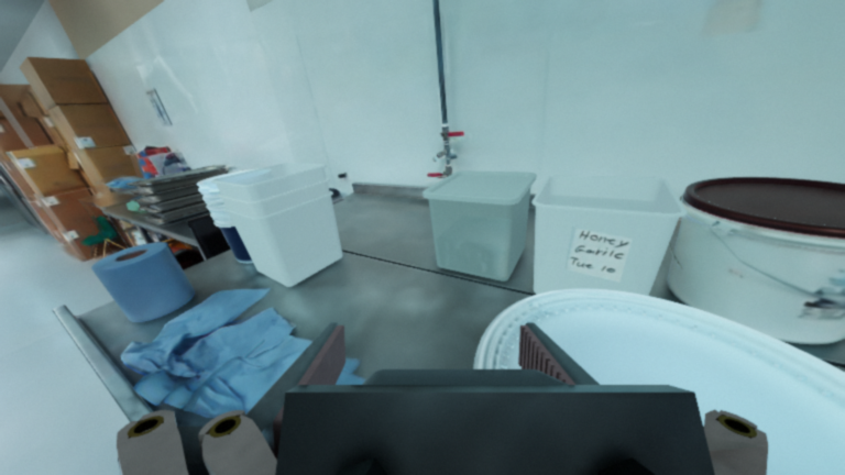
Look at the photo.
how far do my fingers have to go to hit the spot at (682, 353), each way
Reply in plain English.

Estimate: 0.225 metres to the right, 0.067 metres down and 0.089 metres forward.

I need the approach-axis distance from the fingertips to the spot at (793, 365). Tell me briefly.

Approx. 0.067 metres.

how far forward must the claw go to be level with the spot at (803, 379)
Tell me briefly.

Estimated 0.059 metres.

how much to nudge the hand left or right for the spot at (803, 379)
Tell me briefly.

0.290 metres to the right, approximately.

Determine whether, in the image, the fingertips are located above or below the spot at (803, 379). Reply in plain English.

The fingertips appear above the spot at (803, 379) in the image.

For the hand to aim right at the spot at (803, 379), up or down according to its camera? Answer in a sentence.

Head down to aim at the spot at (803, 379).

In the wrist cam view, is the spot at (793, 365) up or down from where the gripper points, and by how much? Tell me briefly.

Estimate: 0.065 metres down.

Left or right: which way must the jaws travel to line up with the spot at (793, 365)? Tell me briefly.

Right, I think.

